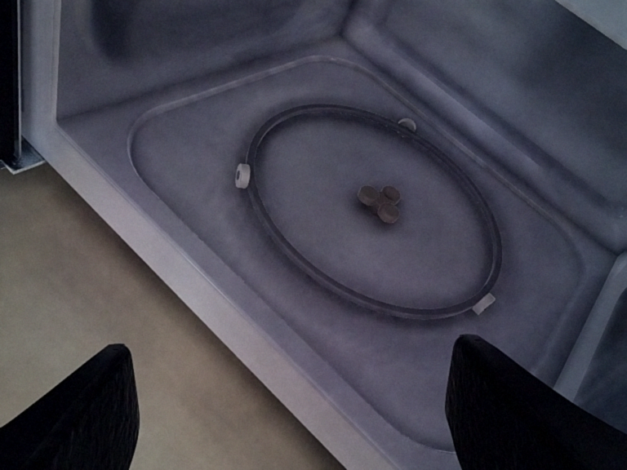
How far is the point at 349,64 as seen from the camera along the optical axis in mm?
437

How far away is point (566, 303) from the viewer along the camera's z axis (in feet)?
1.14

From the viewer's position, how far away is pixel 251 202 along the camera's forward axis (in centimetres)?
31.1

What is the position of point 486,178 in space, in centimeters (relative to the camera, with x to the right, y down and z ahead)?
(12.7, -4.2, 40.8)

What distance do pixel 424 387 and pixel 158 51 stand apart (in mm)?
229

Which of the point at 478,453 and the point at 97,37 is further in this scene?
the point at 97,37

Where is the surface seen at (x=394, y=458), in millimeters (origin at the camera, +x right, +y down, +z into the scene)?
(34, 94, 233)

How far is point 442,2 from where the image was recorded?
1.309 feet

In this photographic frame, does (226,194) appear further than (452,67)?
No

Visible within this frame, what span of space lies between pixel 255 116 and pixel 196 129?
50 millimetres

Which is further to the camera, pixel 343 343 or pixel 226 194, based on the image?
pixel 226 194

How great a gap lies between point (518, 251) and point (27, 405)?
298 millimetres

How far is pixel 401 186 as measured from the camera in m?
0.37

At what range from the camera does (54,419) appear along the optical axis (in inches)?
3.56

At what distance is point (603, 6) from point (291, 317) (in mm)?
185

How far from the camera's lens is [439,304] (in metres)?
0.32

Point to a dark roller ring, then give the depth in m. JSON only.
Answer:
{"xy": [482, 301], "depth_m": 0.313}

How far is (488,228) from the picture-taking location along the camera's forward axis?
0.38m
